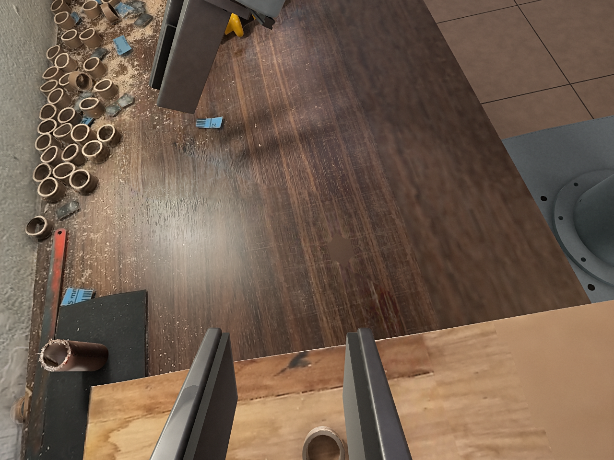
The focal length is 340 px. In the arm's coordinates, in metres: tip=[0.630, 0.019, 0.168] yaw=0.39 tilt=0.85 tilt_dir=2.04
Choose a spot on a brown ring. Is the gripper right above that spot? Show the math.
Brown ring: at (98, 67)
Spot straight below the gripper: (311, 366)
Error right in the image ≈ -0.248 m
Error up in the image ≈ 0.318 m
Image right, in the arm's axes = (cos(yaw), sin(yaw)) = (cos(0.39), sin(0.39)) = (0.925, 0.380)
Image up, in the arm's axes = (-sin(yaw), cos(yaw)) = (-0.380, 0.925)
Move = error right × image right + error up × image up = -0.248 × (0.925, 0.380) + 0.318 × (-0.380, 0.925) = (-0.350, 0.200) m
Goal = tip + move = (0.630, 0.019) + (-0.350, 0.200) = (0.280, 0.219) m
Length of the move = √((-0.350)² + 0.200²) = 0.403 m
Lined up (within 0.02 m)? 0.403 ≥ 0.02, so no
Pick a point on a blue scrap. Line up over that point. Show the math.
Blue scrap: at (77, 297)
Spot straight below the gripper: (311, 366)
Error right in the image ≈ -0.210 m
Error up in the image ≈ 0.056 m
Image right, in the arm's axes = (cos(yaw), sin(yaw)) = (cos(0.39), sin(0.39)) = (0.925, 0.380)
Image up, in the arm's axes = (-sin(yaw), cos(yaw)) = (-0.380, 0.925)
Move = error right × image right + error up × image up = -0.210 × (0.925, 0.380) + 0.056 × (-0.380, 0.925) = (-0.216, -0.028) m
Goal = tip + move = (0.630, 0.019) + (-0.216, -0.028) = (0.414, -0.009) m
Length of the move = √((-0.216)² + (-0.028)²) = 0.218 m
Lined up already (within 0.02 m)? 0.218 ≥ 0.02, so no
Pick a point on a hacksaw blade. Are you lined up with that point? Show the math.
Hacksaw blade: at (52, 285)
Spot straight below the gripper: (311, 366)
Error right in the image ≈ -0.236 m
Error up in the image ≈ 0.067 m
Image right, in the arm's axes = (cos(yaw), sin(yaw)) = (cos(0.39), sin(0.39)) = (0.925, 0.380)
Image up, in the arm's axes = (-sin(yaw), cos(yaw)) = (-0.380, 0.925)
Move = error right × image right + error up × image up = -0.236 × (0.925, 0.380) + 0.067 × (-0.380, 0.925) = (-0.244, -0.028) m
Goal = tip + move = (0.630, 0.019) + (-0.244, -0.028) = (0.386, -0.009) m
Length of the move = √((-0.244)² + (-0.028)²) = 0.246 m
Lined up (within 0.02 m)? 0.246 ≥ 0.02, so no
